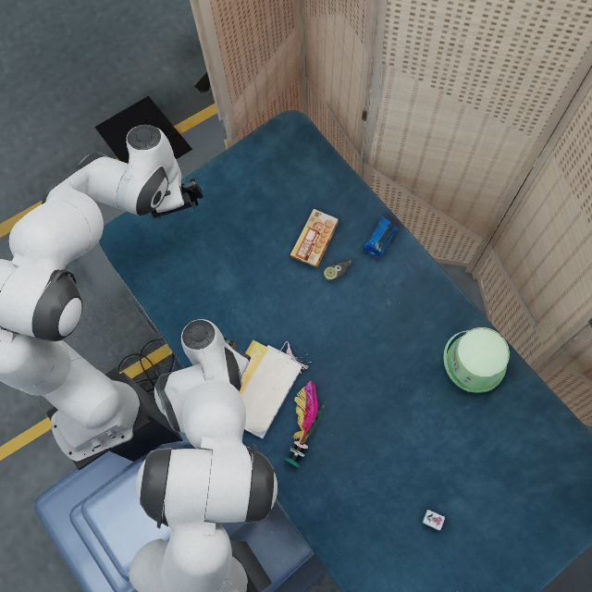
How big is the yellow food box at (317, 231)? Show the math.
True size ≈ 15.4 cm
Edges: (303, 262), (326, 213)
Size in the image = √((326 - 303)² + (262 - 213)²) = 54 px
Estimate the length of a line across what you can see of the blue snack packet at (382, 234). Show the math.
True size ≈ 10.4 cm
Edges: (371, 254), (390, 222)
Size in the image = √((390 - 371)² + (254 - 222)²) = 37 px
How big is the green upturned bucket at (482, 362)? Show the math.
True size ≈ 15.4 cm
Edges: (444, 360), (508, 360)
Size in the image = 508 - 444 = 64 px
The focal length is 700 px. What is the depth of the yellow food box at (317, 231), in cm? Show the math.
Depth = focal length · true size / size in the image = 700 · 15.4 / 54 = 199.6 cm
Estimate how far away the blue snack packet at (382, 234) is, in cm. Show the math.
Depth = focal length · true size / size in the image = 700 · 10.4 / 37 = 196.8 cm
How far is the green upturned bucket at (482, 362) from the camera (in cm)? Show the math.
Depth = focal length · true size / size in the image = 700 · 15.4 / 64 = 168.4 cm
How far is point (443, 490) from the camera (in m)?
1.673
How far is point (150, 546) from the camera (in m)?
1.299
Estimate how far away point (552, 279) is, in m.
1.910
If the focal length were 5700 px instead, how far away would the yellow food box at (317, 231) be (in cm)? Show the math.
Depth = focal length · true size / size in the image = 5700 · 15.4 / 54 = 1625.6 cm
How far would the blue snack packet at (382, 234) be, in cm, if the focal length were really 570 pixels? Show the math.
Depth = focal length · true size / size in the image = 570 · 10.4 / 37 = 160.2 cm
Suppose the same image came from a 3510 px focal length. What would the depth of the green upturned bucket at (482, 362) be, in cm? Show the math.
Depth = focal length · true size / size in the image = 3510 · 15.4 / 64 = 844.6 cm
